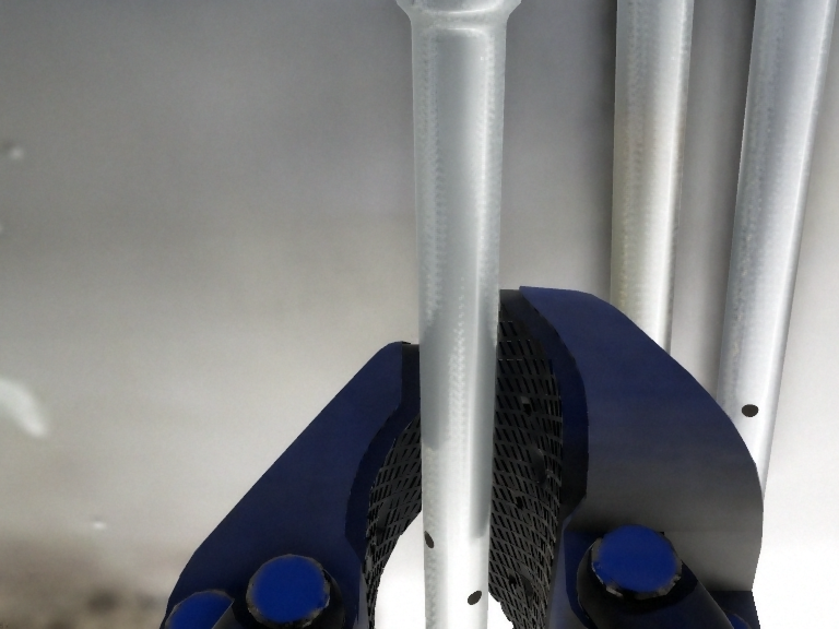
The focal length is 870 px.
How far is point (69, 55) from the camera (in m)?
0.147
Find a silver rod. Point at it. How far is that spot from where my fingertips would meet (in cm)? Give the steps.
Where the fingertips would meet: at (457, 353), depth ≈ 13.3 cm
Silver rod: at (782, 80), depth ≈ 13.2 cm
Ahead = object depth - fingertip depth = 13.2 - 13.3 = -0.1 cm
Right of the fingertips ≈ 4.9 cm
Down from the fingertips ≈ -4.1 cm
Straight-line distance = sqrt(ahead^2 + right^2 + down^2) = sqrt((-0.1)^2 + 4.9^2 + (-4.1)^2) = 6.4 cm
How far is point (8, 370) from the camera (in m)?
0.180
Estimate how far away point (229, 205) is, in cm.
15.9
